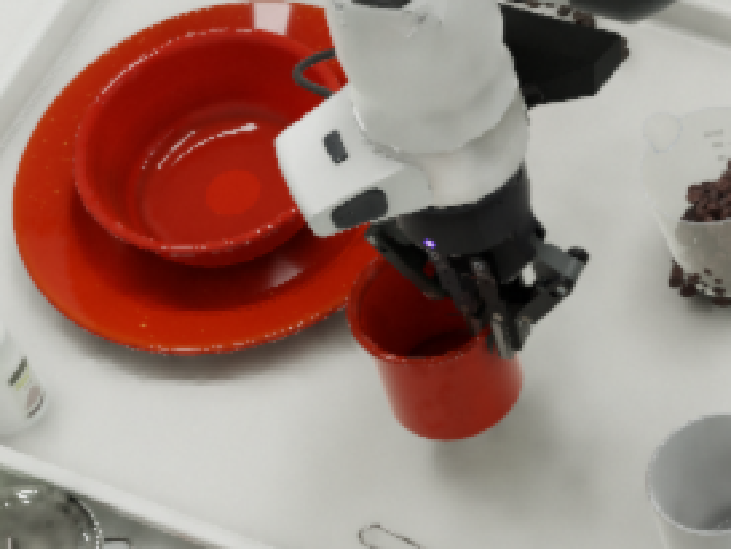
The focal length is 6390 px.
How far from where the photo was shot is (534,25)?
3.43 metres

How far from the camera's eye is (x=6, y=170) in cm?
380.3

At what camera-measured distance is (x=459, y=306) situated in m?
3.49

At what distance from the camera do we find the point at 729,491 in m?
3.52

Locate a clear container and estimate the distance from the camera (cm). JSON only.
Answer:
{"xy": [702, 129], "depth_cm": 361.6}

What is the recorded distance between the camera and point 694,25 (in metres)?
3.74

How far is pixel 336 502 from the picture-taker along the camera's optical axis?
11.826 ft

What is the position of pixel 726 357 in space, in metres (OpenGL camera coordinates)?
(0.204, -0.047, -3.605)

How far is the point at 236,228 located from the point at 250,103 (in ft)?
0.28

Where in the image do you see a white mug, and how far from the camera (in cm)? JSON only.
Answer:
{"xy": [724, 534], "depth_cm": 341.7}

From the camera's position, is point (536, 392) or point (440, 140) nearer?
point (440, 140)

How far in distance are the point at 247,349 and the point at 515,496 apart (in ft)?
0.66

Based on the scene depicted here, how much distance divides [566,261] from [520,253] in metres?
0.03

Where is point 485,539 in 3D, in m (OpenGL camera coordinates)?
(0.067, -0.148, -3.567)

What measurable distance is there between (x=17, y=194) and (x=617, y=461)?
1.370 ft

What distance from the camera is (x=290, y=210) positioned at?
144.24 inches

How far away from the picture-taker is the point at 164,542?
362.1cm
